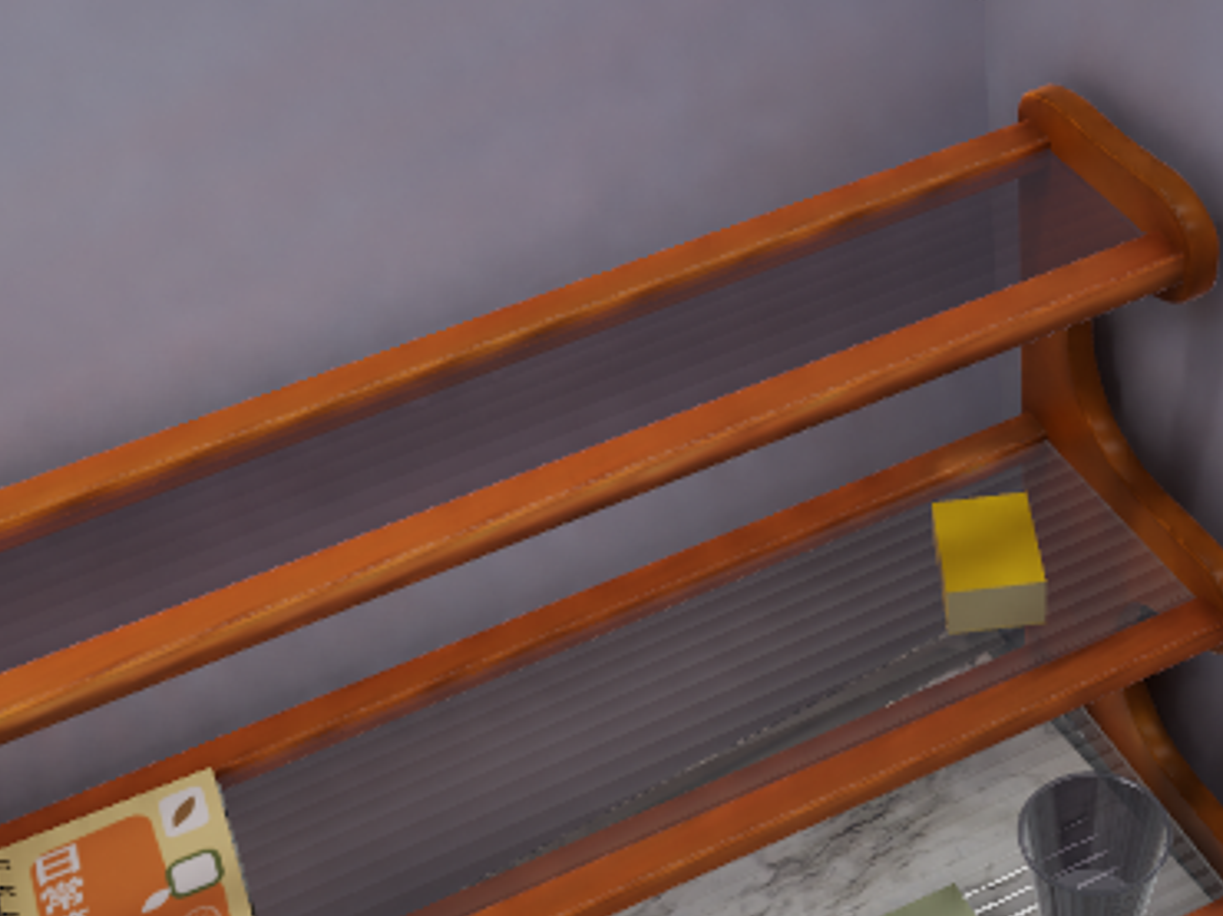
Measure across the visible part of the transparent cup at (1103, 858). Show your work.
Physical span ≈ 5.7 cm
Endpoints: (1031, 879), (1172, 839)
Span in pixels = √((1172 - 1031)² + (879 - 839)²) = 147 px
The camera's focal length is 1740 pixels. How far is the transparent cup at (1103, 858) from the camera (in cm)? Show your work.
Distance = focal length × physical span / span in pixels = 1740 × 5.7 / 147 = 67.5 cm
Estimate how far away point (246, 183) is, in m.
0.542
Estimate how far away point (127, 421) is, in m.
0.573
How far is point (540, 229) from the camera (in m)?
0.607
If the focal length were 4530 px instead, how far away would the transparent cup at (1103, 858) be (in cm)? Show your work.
Distance = focal length × physical span / span in pixels = 4530 × 5.7 / 147 = 175.7 cm
